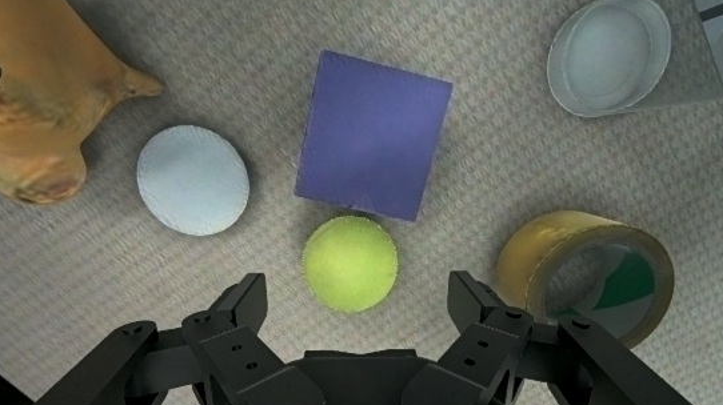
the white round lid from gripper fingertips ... 138 millimeters.
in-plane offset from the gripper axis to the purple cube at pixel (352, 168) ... Left: 2 millimeters and up: 54 millimeters.
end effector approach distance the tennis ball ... 35 millimeters.
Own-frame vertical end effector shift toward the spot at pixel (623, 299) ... Down.
